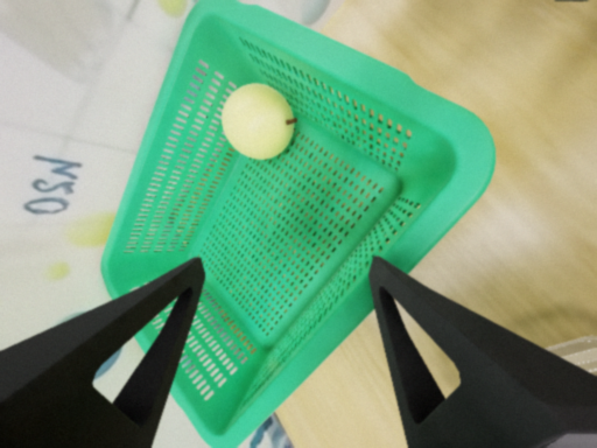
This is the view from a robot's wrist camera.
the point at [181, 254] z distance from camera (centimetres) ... 34.3
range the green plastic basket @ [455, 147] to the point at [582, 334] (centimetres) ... 20.1
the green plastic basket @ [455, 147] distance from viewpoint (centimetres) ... 11.4
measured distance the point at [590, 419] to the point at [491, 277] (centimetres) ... 20.4
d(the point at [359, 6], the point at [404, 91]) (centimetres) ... 18.9
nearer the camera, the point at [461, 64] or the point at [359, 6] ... point at [461, 64]
